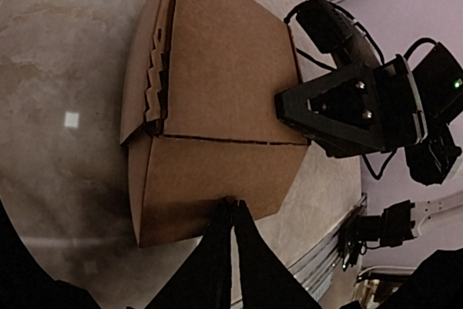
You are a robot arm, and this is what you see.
### Along the direction of approach, how far does pixel x=119, y=121 lie ahead of the tips? Answer in metres. Just the number.
0.030

### how far forward must the claw go to be level with pixel x=397, y=72
Answer in metres. Just the number.
0.043

### How far does the hand have to reach forward to get level with pixel x=112, y=31? Answer in metres. Just the number.
0.063

### Is my end effector aligned on pixel x=119, y=121 inside 0.03 meters? Answer yes or no.
no

### Pixel x=397, y=72: left or right of the hand?
right

### Determine the left-right offset of pixel x=112, y=31 from the fingertips. Answer in metres.
left: 0.084

